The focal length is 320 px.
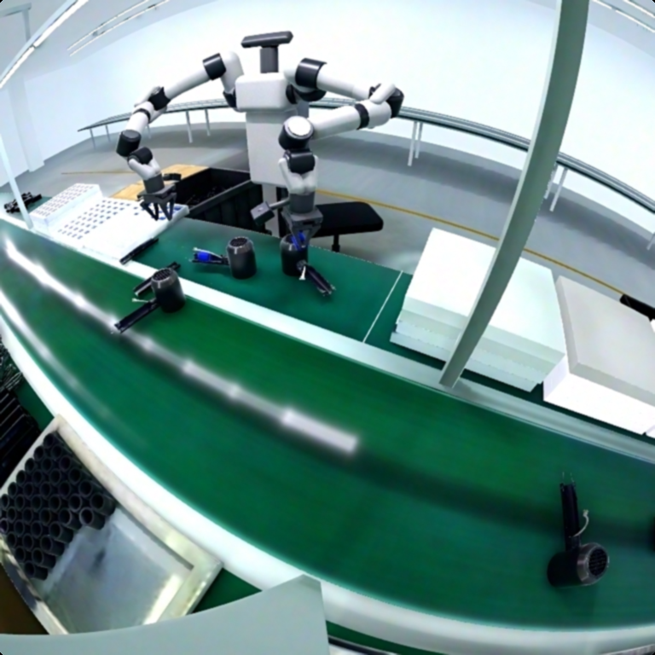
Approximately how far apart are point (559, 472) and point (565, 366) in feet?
0.722

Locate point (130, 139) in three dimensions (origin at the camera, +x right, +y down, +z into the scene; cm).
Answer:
(-51.0, -48.6, 61.0)

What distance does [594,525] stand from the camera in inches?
15.02

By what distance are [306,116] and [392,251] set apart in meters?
1.382

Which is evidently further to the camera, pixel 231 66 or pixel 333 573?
pixel 231 66

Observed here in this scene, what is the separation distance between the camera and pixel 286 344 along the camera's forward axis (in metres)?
0.695

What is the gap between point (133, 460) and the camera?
48.4cm

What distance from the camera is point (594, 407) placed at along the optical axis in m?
0.527

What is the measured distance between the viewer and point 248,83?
764 millimetres

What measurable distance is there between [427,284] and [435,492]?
0.398m

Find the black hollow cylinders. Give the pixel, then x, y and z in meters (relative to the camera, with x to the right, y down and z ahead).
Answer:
[31,519], at (-0.538, 0.350, 0.320)

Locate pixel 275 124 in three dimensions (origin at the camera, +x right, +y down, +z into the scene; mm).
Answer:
(-169, -652, 872)

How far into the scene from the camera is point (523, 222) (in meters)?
0.345

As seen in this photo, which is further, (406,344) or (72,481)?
(406,344)

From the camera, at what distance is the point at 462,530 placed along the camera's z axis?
1.387 feet

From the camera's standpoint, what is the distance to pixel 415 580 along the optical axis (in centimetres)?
37.0

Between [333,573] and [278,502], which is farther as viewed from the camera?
[278,502]

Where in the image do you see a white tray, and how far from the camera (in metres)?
(60, 237), 1.020 metres

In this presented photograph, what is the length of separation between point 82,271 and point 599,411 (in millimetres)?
1595
